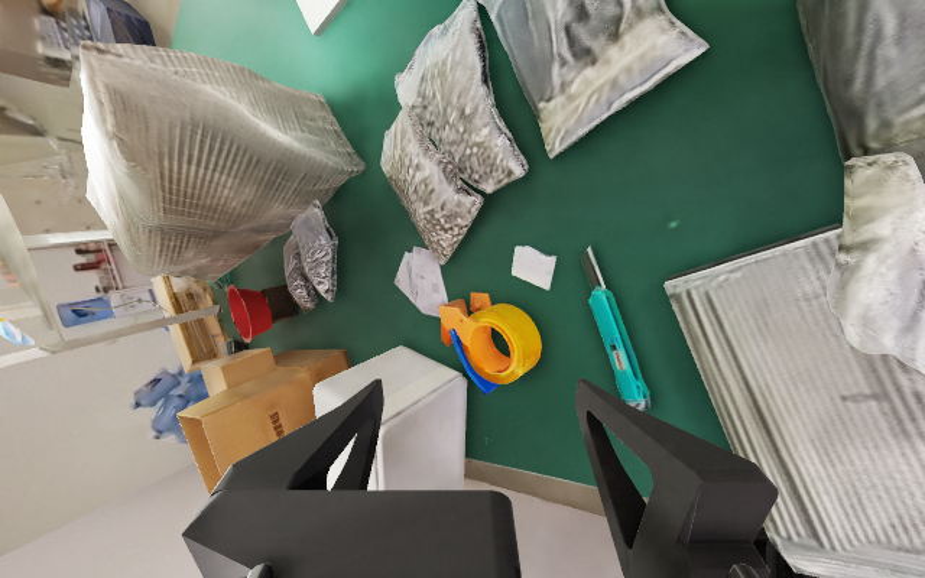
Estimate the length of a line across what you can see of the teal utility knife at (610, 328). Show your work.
True span: about 17.7 cm
Edges: (583, 254), (636, 398)
Span in pixels = sqrt((636 - 583)^2 + (398 - 254)^2) = 153 px
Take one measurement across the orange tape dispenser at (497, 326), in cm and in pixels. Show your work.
True span: about 11.4 cm
Edges: (459, 356), (521, 309)
Span in pixels = sqrt((521 - 459)^2 + (356 - 309)^2) = 78 px
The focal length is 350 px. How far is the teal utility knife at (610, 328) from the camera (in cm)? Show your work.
Distance from the camera = focal length * true span / span in pixels = 350 * 17.7 / 153 = 40.5 cm
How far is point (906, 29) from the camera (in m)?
0.213
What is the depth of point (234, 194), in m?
0.624
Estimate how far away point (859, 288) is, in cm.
23.6
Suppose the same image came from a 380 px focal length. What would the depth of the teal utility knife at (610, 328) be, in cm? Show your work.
Distance from the camera = focal length * true span / span in pixels = 380 * 17.7 / 153 = 44.0 cm
